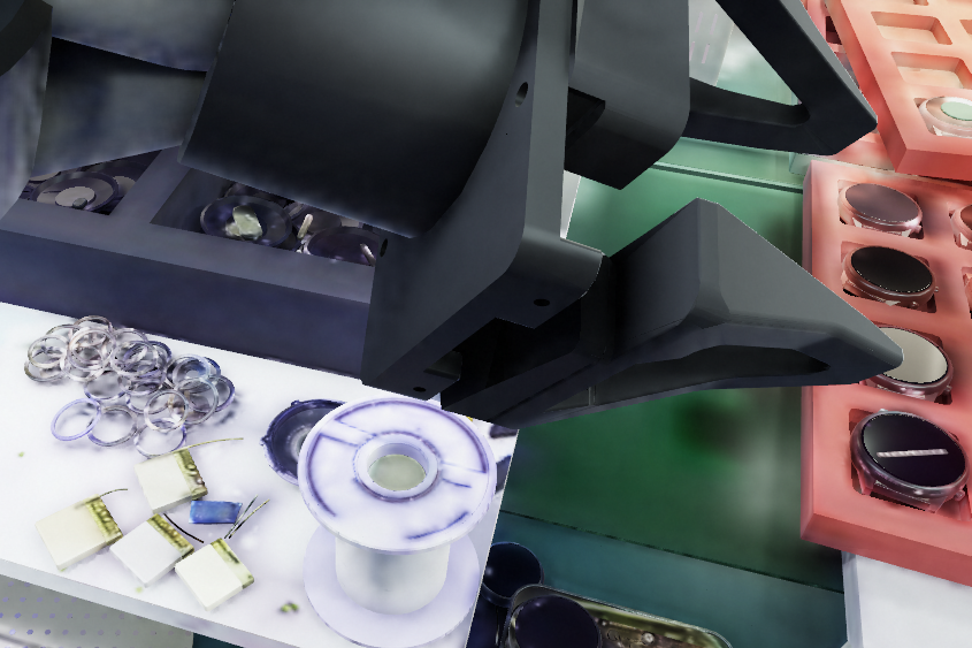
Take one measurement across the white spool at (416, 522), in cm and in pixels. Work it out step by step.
Real span: about 4.8 cm
Opposite edges: (318, 522), (478, 522)
Span in the image = 478 - 318 = 160 px
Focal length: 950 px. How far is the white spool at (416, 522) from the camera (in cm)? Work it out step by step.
Distance from the camera = focal length * real span / span in the image = 950 * 4.8 / 160 = 28.5 cm
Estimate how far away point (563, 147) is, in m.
0.142
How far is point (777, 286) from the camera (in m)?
0.156
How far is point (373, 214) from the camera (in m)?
0.170
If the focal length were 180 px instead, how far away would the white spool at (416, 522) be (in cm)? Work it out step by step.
Distance from the camera = focal length * real span / span in the image = 180 * 4.8 / 160 = 5.4 cm
